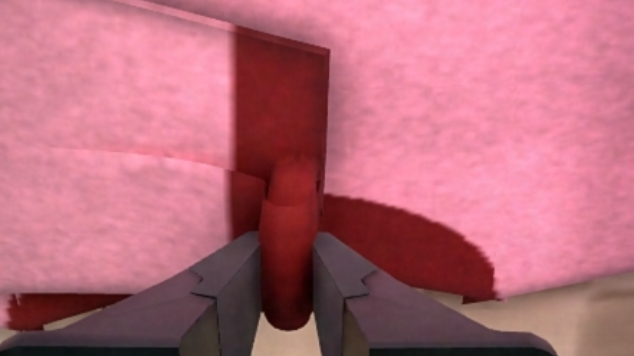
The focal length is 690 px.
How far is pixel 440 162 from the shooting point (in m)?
0.190

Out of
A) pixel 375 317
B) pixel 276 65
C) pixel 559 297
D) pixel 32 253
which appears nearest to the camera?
pixel 375 317

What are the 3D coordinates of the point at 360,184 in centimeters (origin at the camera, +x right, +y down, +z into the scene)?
(1.2, 0.2, 19.2)

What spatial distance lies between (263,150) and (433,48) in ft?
0.166

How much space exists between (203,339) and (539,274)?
13.0 cm

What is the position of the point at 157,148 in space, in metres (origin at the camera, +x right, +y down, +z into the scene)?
(-0.040, -0.007, 0.172)

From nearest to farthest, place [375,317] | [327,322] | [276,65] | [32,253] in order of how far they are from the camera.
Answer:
[375,317], [327,322], [276,65], [32,253]

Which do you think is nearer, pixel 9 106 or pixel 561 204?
pixel 9 106

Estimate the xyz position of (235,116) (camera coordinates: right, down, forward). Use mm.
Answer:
(-20, -15, 165)

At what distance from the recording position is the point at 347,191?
0.193 meters

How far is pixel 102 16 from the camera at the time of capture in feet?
0.524

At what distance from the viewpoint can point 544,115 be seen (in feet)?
0.608

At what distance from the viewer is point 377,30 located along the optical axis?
173 millimetres

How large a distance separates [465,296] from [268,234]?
8.6cm

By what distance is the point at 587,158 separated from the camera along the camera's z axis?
19.2 centimetres

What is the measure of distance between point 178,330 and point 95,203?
8.6cm

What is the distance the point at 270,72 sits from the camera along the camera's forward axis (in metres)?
0.161

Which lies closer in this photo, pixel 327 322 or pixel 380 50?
pixel 327 322

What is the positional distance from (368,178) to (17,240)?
9.7 cm

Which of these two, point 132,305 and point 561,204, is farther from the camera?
point 561,204

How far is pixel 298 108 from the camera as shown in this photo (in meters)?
0.164

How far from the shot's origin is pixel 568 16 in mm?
173

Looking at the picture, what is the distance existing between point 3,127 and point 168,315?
3.58 inches
